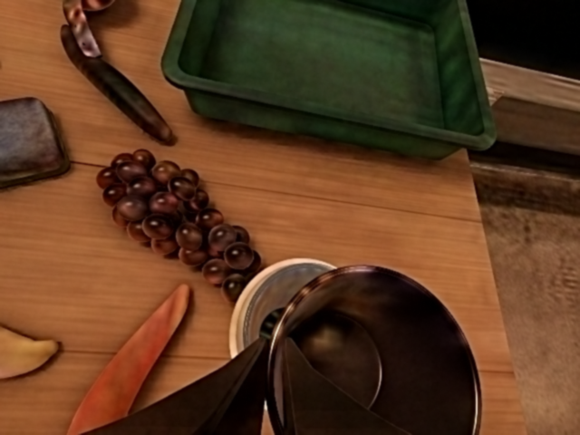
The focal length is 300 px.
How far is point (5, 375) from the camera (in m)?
0.203
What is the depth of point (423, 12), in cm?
45.1
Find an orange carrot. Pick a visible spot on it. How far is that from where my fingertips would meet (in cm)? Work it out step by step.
Where the fingertips would meet: pixel (274, 346), depth ≈ 10.6 cm
Orange carrot: pixel (117, 393), depth ≈ 19.9 cm
Ahead = object depth - fingertip depth = 19.9 - 10.6 = 9.3 cm
Right of the fingertips ≈ -10.8 cm
Down from the fingertips ≈ 7.0 cm
Straight-line distance = sqrt(ahead^2 + right^2 + down^2) = sqrt(9.3^2 + (-10.8)^2 + 7.0^2) = 15.9 cm
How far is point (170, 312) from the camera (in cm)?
23.1
